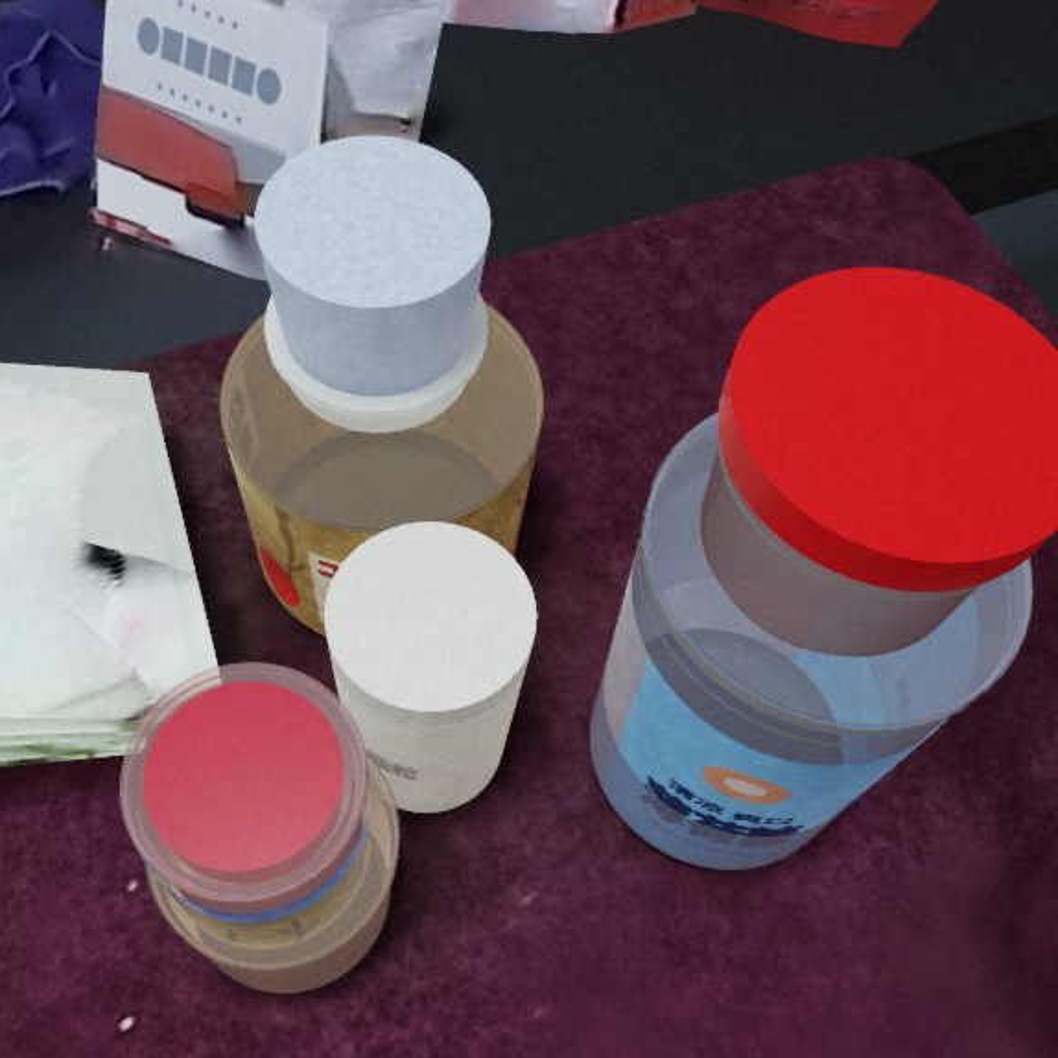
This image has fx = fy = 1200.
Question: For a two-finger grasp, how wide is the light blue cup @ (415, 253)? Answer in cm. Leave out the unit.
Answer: 6.7

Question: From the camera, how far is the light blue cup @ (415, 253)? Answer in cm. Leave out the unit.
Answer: 37.1

